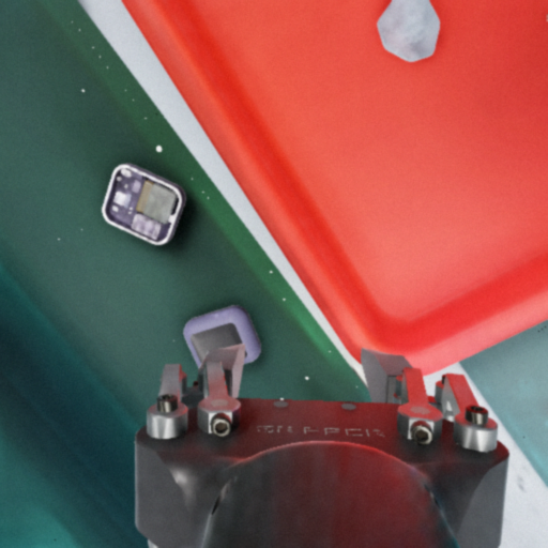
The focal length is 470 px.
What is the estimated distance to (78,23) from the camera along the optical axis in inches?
10.30

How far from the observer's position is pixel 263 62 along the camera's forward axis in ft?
0.80

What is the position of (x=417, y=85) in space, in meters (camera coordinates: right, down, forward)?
(0.074, -0.097, 0.240)

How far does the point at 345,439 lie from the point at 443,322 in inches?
6.29

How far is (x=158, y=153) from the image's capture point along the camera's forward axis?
277 millimetres

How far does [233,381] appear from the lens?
17.9 centimetres

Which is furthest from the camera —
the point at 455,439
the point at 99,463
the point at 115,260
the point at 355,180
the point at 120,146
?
the point at 99,463

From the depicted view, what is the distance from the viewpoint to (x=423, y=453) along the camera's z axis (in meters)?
0.11

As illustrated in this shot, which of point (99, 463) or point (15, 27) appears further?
point (99, 463)

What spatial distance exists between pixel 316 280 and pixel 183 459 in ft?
0.48

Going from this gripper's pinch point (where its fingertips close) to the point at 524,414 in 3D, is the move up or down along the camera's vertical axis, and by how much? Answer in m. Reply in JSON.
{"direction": "down", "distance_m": 0.050}

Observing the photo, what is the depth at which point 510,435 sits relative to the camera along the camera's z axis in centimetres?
29.6

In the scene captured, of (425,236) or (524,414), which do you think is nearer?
(425,236)

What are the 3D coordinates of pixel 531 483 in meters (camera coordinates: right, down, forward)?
(0.164, 0.133, 0.297)

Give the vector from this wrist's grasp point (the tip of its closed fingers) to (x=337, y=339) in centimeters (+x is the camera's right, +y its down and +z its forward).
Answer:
(2.5, 0.2, 5.4)

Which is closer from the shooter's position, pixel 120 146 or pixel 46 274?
pixel 120 146

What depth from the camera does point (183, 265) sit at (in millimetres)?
296

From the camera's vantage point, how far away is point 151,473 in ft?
0.36

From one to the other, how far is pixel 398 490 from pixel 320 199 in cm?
19.9

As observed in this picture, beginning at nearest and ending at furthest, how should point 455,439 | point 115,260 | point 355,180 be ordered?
1. point 455,439
2. point 355,180
3. point 115,260

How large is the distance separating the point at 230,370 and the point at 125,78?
0.19 meters

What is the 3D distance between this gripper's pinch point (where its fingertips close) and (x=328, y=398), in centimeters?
9.0

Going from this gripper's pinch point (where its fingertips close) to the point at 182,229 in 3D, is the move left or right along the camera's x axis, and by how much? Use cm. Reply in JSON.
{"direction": "left", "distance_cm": 7.1}

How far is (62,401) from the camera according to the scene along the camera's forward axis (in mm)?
342

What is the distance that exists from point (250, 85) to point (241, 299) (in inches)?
4.98

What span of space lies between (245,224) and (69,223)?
4.62 inches

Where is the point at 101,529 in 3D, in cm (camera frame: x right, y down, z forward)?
(-13.9, 20.5, 37.4)
